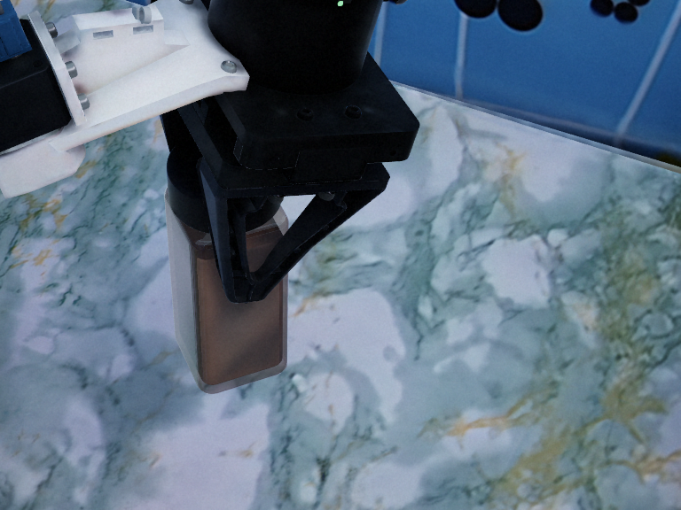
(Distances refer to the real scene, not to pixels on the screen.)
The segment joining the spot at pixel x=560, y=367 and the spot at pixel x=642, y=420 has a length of 4.8 cm.
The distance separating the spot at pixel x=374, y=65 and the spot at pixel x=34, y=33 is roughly 12.1 cm.
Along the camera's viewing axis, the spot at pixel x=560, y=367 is 71.8 cm out.
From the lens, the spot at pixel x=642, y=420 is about 69.8 cm away.
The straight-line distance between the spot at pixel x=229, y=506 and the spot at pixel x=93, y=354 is 11.3 cm.
